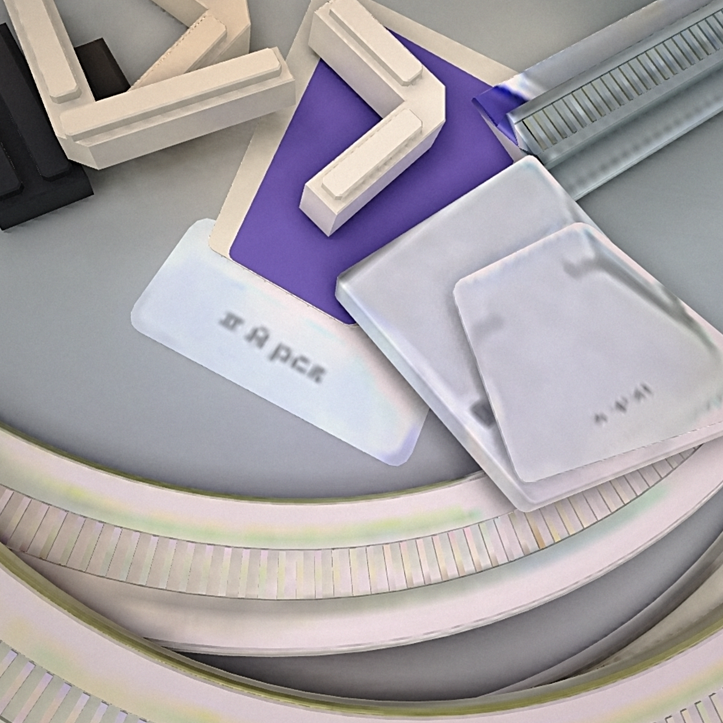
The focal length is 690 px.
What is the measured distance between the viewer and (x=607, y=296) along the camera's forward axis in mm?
123

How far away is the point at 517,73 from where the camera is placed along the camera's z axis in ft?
0.487

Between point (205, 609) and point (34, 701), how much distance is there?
0.083 ft

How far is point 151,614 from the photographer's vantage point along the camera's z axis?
0.341 feet

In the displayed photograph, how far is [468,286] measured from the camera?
0.117m

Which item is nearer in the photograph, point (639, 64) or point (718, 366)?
point (718, 366)

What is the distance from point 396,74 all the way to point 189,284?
5.4cm

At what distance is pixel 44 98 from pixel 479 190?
76 mm

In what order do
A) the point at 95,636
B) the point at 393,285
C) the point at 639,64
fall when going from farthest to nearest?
the point at 639,64 → the point at 393,285 → the point at 95,636

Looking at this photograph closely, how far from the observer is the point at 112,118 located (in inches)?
4.30

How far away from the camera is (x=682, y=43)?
15.1cm

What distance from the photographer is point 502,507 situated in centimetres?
12.0

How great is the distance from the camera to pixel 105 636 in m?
0.097

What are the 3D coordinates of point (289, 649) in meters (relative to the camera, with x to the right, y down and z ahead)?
(-0.011, 0.044, 0.107)

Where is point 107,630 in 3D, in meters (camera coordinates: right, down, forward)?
(-0.036, 0.038, 0.098)

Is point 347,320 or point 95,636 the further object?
point 347,320

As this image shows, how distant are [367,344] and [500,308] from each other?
26 mm

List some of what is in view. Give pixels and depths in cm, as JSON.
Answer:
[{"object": "grey straight rails", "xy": [618, 117], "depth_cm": 14.2}, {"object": "black plate", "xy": [18, 132], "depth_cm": 11.8}, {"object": "white label card", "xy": [286, 368], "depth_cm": 12.4}, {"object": "white card packet", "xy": [606, 347], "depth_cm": 12.0}, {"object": "cream angle brick", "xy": [125, 120], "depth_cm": 11.0}]
